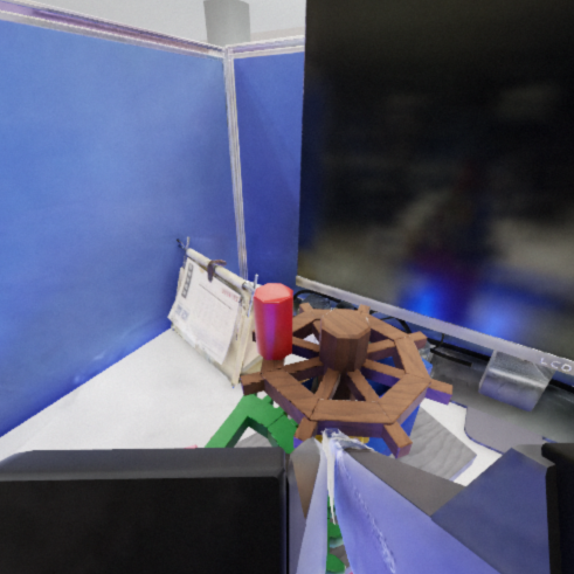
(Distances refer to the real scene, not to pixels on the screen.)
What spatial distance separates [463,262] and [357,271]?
120mm

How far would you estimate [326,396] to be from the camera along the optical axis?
0.347 feet

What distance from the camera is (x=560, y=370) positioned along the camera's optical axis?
304mm

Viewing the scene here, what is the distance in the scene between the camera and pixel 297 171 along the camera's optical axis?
0.553m

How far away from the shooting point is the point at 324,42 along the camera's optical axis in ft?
1.027

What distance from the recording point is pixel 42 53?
0.330m

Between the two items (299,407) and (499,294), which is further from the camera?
(499,294)

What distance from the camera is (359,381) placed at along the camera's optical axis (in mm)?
112

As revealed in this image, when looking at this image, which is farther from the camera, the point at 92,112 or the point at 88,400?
the point at 88,400

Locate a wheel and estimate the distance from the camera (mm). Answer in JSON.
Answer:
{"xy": [283, 333], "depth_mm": 113}

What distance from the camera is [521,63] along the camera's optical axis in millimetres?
240

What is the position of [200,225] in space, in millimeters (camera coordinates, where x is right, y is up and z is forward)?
(-163, 116, 579)

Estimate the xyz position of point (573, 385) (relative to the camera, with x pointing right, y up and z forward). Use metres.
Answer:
(0.428, -0.147, 0.455)

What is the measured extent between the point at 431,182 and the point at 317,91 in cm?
15.8

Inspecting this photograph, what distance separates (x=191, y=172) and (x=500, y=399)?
23.18 inches

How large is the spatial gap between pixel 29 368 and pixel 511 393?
2.076 ft

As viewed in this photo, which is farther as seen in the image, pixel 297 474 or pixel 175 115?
pixel 175 115

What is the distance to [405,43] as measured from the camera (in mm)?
276
